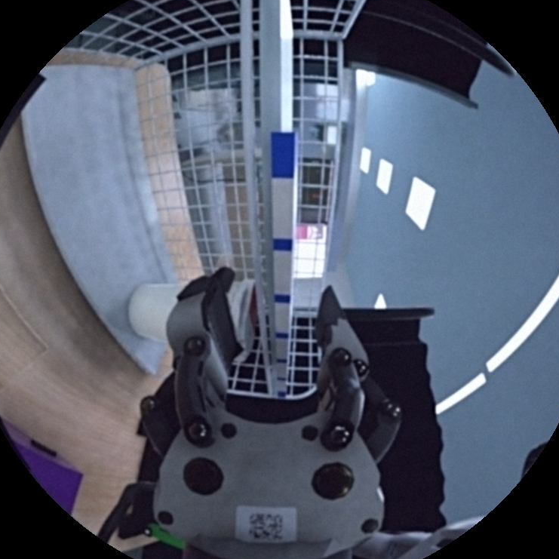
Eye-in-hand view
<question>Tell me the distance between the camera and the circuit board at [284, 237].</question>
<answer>about 2.9 inches</answer>
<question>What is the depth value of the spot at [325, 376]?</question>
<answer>about 3.4 inches</answer>
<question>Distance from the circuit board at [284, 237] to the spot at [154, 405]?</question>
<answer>about 3.2 inches</answer>
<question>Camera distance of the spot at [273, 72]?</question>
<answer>about 2.3 inches</answer>
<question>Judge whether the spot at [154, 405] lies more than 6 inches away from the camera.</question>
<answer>no</answer>
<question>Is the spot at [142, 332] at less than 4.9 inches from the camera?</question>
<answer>no</answer>
